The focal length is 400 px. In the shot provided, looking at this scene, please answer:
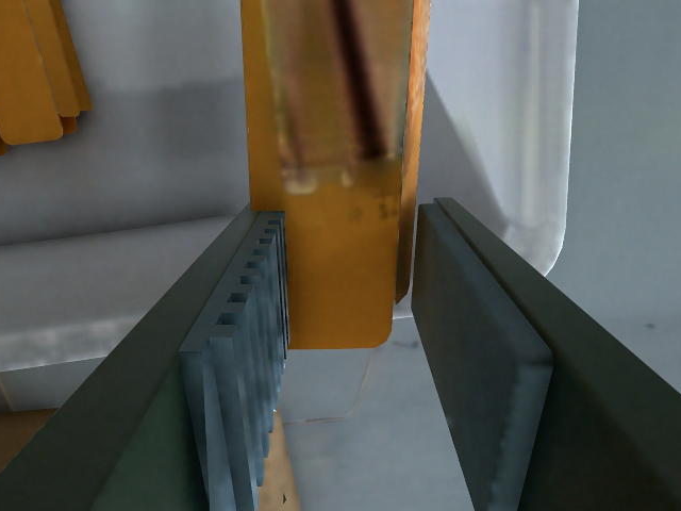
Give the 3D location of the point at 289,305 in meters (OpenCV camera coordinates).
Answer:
(-0.009, 0.009, 0.074)

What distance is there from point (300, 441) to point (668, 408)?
0.245 m

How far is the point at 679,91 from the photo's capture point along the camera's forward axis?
0.621 ft

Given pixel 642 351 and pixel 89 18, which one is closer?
pixel 89 18

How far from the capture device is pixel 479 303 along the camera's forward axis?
0.140ft

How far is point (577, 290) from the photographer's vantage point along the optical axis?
0.220 metres

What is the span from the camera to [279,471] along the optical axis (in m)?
0.211

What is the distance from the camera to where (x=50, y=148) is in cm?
18.2

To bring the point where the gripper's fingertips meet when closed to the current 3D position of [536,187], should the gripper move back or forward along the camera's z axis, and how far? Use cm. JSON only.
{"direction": "forward", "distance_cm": 2.5}

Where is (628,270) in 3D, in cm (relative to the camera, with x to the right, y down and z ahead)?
(15.1, 0.8, 21.7)

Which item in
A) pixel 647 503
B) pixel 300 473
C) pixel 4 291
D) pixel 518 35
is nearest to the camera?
pixel 647 503

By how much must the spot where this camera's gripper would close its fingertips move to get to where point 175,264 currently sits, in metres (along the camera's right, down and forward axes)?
(-0.061, 0.003, 0.063)

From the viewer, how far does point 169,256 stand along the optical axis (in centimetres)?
15.2

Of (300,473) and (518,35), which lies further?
(300,473)

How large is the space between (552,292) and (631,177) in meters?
0.203

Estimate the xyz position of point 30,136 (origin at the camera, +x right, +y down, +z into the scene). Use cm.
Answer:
(-12.8, -4.9, 16.3)

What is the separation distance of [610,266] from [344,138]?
20.7 centimetres

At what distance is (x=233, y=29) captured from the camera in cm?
17.0

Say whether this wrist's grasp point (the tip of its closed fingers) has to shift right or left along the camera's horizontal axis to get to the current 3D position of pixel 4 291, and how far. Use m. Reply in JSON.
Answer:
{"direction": "left", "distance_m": 0.122}

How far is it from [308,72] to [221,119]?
0.433 ft

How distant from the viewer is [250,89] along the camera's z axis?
63 millimetres

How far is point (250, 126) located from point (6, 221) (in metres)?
0.195

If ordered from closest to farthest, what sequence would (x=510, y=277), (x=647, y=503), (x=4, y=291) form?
(x=647, y=503) < (x=510, y=277) < (x=4, y=291)

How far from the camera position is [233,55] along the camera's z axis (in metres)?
0.173

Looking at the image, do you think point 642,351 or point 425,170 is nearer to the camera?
point 425,170

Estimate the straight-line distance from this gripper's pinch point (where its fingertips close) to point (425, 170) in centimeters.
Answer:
10.2

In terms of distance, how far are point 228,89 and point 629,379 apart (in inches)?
7.20
